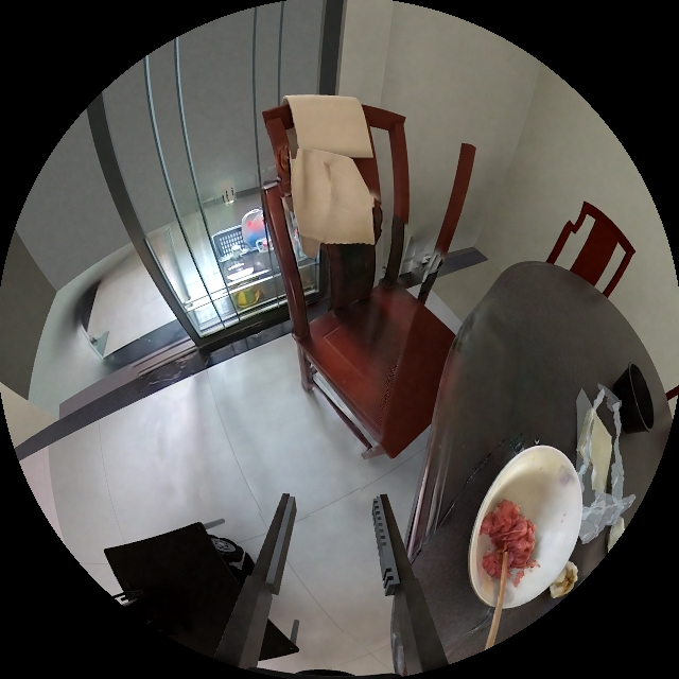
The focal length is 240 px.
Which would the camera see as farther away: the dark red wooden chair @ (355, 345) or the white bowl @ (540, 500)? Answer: dark red wooden chair
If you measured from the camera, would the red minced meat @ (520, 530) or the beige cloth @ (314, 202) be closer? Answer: red minced meat
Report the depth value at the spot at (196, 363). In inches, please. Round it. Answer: 41
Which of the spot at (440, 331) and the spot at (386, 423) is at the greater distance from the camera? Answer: spot at (440, 331)
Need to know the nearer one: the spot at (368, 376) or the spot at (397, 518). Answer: spot at (368, 376)
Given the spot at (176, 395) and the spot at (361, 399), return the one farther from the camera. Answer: spot at (176, 395)
